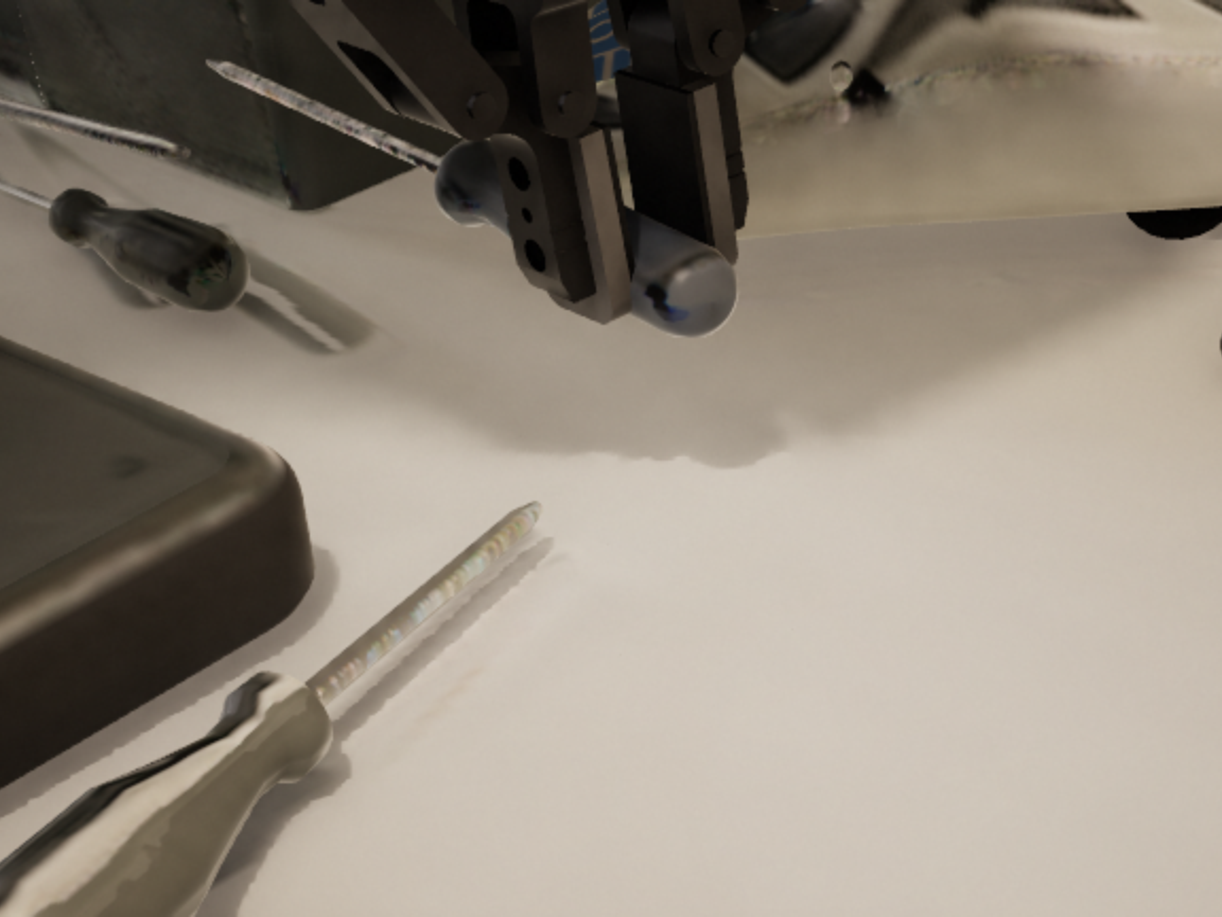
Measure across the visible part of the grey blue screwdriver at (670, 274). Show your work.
Physical span ≈ 1.8 cm
Edges: (647, 324), (689, 236)
Span in the image = √((689 - 647)² + (324 - 236)²) = 98 px
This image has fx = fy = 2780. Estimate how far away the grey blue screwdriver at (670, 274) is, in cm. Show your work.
Depth = focal length × physical span / span in the image = 2780 × 1.8 / 98 = 51.1 cm
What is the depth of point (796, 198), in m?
0.592
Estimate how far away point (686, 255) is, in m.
0.497
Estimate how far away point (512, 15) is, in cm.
49.1
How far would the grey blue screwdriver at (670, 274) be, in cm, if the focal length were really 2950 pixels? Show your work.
Depth = focal length × physical span / span in the image = 2950 × 1.8 / 98 = 54.2 cm
